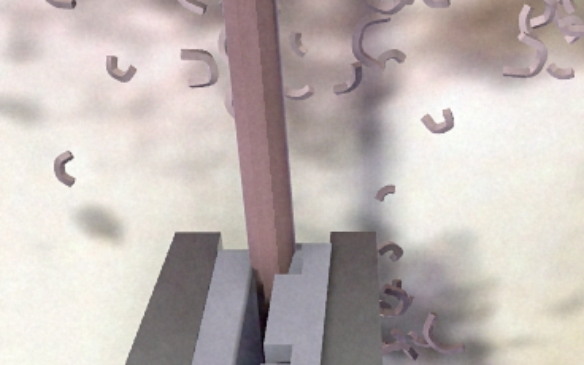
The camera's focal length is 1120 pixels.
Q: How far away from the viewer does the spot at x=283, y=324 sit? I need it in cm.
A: Approximately 7.9 cm.
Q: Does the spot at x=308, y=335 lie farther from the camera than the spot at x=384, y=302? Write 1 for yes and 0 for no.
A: 0
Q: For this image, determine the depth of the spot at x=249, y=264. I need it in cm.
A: Approximately 8.6 cm.
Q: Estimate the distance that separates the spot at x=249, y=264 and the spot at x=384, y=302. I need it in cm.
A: Approximately 3.2 cm.
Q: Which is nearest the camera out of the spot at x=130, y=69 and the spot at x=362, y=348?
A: The spot at x=362, y=348.
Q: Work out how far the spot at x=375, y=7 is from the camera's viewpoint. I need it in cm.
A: Approximately 9.8 cm.
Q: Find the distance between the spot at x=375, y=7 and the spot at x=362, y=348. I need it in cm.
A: Approximately 3.4 cm.
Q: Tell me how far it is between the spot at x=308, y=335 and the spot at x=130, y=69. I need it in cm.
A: Approximately 3.6 cm.
